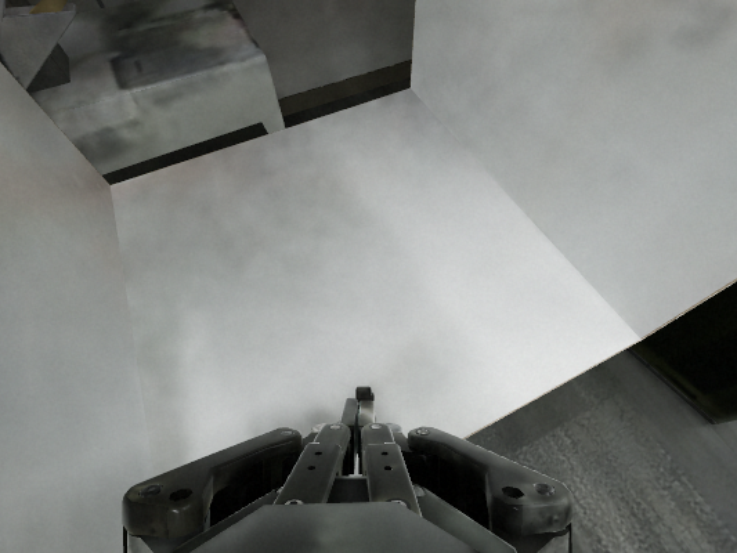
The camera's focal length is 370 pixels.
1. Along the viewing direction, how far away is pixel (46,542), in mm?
about 124 millimeters
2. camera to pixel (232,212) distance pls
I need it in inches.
about 11.5 inches
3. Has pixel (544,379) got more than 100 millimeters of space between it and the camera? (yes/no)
yes
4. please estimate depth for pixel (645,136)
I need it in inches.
about 6.9 inches
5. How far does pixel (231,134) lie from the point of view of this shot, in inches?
about 14.5 inches
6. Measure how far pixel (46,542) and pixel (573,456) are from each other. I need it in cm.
about 77.4 centimeters
